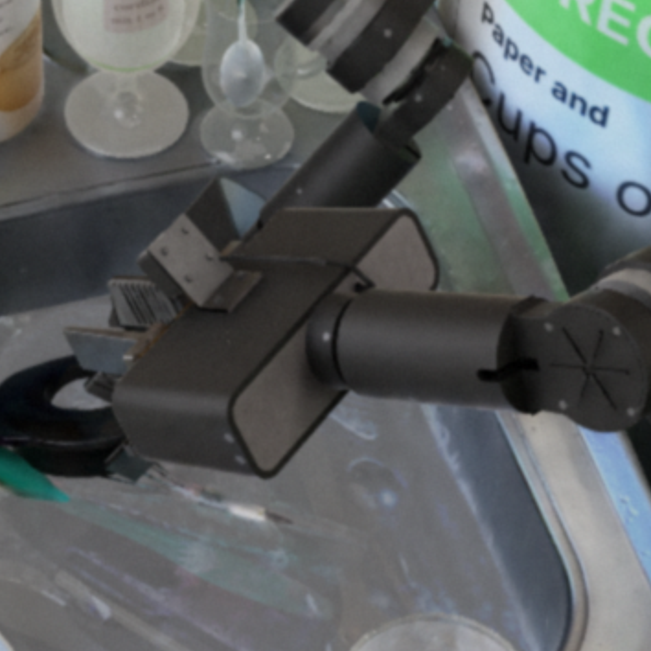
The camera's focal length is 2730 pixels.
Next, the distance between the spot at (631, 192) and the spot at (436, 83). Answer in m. 0.27 m
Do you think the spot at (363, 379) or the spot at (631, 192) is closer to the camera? The spot at (363, 379)
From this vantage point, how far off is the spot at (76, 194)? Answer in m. 1.68 m
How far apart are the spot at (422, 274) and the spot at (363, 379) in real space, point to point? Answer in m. 0.09 m
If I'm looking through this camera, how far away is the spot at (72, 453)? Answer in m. 1.62 m
